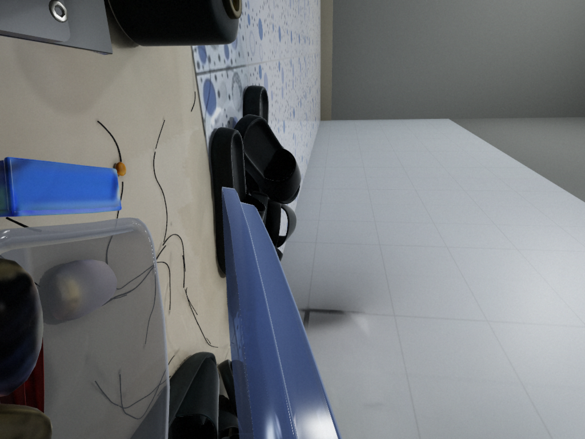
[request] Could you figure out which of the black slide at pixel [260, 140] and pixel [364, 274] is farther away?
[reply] pixel [364, 274]
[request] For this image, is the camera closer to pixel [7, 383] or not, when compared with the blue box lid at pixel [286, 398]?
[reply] No.
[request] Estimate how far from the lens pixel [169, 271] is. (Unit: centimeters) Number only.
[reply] 40.1
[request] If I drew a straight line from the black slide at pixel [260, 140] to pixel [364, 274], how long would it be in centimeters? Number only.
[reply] 68.5
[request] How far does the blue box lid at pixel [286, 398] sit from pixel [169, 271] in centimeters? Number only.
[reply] 36.1
